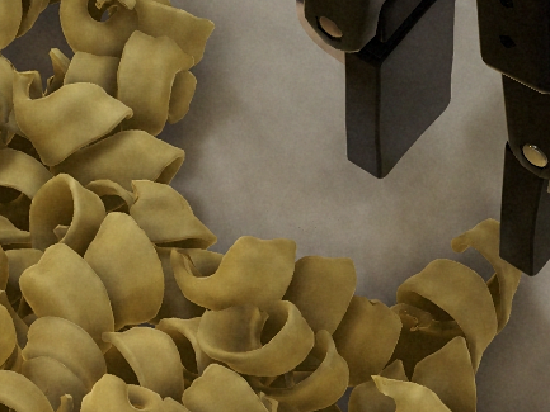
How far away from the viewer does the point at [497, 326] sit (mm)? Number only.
426
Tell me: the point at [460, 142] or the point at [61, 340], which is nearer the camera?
point at [61, 340]
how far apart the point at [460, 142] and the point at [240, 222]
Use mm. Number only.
47
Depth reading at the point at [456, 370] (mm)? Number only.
411
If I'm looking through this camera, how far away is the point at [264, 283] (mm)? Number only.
405
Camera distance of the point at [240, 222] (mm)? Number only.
448
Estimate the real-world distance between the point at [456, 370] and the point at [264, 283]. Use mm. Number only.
37
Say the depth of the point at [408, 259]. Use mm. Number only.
446
